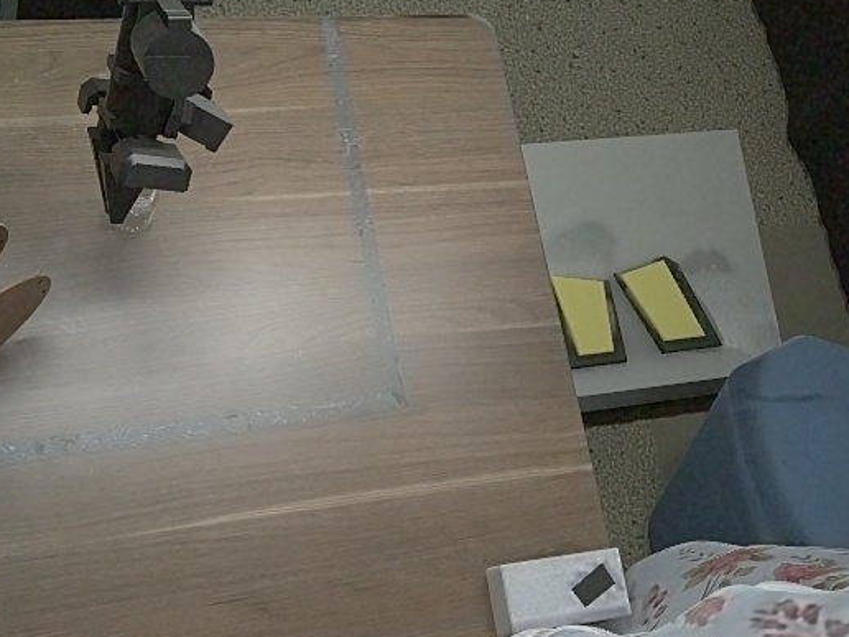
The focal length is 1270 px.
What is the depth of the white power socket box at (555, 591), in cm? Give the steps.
Real size ≈ 14.4 cm
Endpoints: (492, 602), (624, 580)
Size in pixels = √((624 - 492)² + (602 - 580)²) = 134 px
Depth = focal length · real size / size in pixels = 1270 · 14.4 / 134 = 136.5 cm
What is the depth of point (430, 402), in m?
1.389
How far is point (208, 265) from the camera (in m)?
1.364
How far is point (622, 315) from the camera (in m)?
2.299
